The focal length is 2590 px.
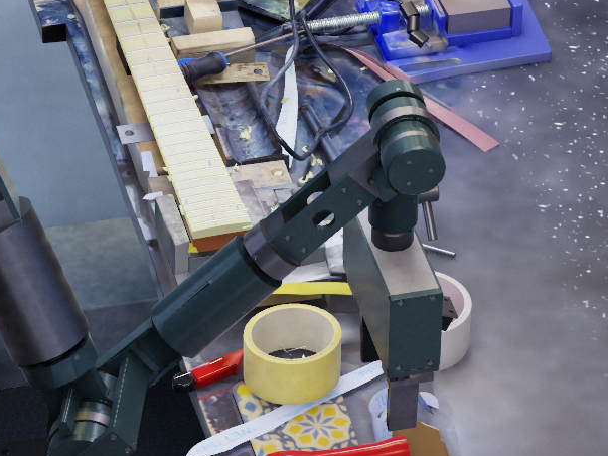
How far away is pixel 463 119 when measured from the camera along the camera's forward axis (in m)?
2.695

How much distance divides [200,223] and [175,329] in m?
0.363

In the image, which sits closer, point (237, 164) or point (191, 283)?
point (191, 283)

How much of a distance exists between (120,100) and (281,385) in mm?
448

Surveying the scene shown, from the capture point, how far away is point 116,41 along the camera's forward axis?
106.48 inches

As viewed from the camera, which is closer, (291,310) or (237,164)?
(291,310)

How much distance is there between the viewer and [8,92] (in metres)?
3.490

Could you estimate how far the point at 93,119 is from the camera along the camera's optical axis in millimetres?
3554

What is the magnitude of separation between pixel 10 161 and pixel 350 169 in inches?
64.53

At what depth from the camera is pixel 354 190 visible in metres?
1.993

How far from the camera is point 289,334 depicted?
7.890 ft

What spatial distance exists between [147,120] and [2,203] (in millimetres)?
682

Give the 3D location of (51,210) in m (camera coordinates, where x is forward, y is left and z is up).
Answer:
(3.636, 0.355, 0.024)

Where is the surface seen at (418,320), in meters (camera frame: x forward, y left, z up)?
(2.055, -0.091, -0.074)

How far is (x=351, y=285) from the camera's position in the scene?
2174 mm

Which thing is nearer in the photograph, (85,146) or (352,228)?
(352,228)

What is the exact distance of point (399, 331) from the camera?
2.058m
